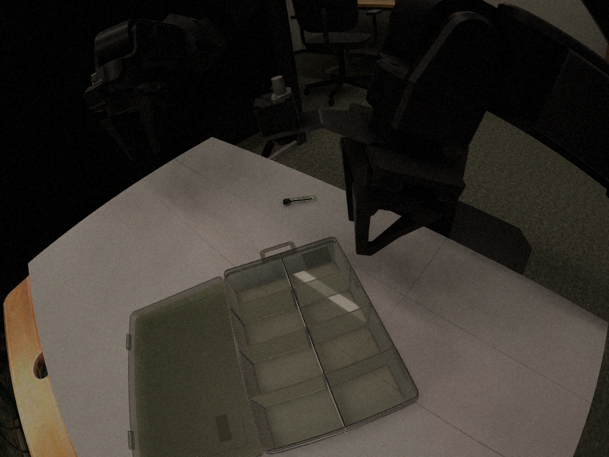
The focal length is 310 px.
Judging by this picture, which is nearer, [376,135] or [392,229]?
[376,135]

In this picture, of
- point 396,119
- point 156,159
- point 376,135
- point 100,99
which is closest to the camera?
point 396,119

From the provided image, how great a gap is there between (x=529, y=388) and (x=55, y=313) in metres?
0.610

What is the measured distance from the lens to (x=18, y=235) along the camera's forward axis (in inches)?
36.56

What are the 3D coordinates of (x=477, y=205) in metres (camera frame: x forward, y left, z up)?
(1.278, -0.791, 0.105)

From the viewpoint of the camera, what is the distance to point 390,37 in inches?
7.38

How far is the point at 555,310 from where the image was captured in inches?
10.61

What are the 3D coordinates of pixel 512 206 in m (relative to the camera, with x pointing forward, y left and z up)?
(1.243, -0.978, 0.105)

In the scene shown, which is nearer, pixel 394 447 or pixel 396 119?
pixel 396 119

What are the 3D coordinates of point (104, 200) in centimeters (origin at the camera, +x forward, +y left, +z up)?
(124.5, 92.4, 13.1)

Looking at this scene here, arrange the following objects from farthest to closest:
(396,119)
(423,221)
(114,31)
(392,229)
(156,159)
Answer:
(156,159) → (114,31) → (392,229) → (423,221) → (396,119)

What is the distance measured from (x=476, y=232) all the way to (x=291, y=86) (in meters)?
1.220

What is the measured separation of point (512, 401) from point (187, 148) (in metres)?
1.617

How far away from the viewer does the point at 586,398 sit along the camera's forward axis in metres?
0.189

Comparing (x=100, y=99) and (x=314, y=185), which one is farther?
(x=314, y=185)

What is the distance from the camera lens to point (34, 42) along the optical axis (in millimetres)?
685

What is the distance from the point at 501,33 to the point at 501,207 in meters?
1.374

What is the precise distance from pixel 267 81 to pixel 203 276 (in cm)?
154.6

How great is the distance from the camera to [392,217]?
1.360ft

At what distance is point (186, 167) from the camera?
59.4 centimetres

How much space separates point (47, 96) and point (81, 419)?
3.850ft

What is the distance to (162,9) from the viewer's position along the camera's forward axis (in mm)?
1019

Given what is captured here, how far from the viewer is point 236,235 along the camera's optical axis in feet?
1.406
